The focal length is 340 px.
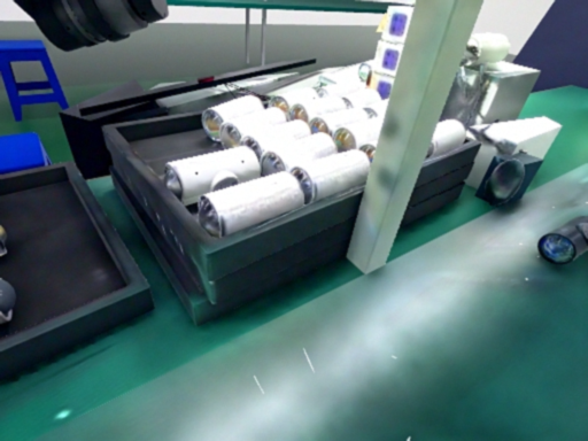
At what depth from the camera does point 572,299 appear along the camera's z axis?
0.46 metres

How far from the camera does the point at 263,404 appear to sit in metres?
0.31

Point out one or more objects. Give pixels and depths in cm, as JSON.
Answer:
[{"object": "pale metal post", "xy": [415, 123], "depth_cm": 32.6}, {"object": "black tray", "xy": [183, 132], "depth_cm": 57.0}]

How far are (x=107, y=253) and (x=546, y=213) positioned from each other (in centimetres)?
73.9

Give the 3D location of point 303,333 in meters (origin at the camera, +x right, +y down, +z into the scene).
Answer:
(0.011, 0.125, 0.373)

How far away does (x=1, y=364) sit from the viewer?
295 millimetres

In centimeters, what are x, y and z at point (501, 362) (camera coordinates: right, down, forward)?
(22.6, 15.5, 36.8)

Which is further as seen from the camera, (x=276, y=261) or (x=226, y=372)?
(x=276, y=261)

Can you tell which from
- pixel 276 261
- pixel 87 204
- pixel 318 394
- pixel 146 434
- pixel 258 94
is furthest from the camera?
pixel 258 94

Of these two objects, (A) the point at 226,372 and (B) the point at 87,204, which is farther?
(B) the point at 87,204

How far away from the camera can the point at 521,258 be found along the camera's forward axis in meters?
0.51

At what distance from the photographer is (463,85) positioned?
0.66 m

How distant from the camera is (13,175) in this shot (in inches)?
19.84

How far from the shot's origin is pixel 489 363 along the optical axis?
0.37 m

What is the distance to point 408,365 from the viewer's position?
1.162 ft

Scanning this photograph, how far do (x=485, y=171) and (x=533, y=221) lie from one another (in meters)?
0.12

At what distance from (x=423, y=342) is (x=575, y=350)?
0.18 meters

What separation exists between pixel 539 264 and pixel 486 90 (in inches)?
13.18
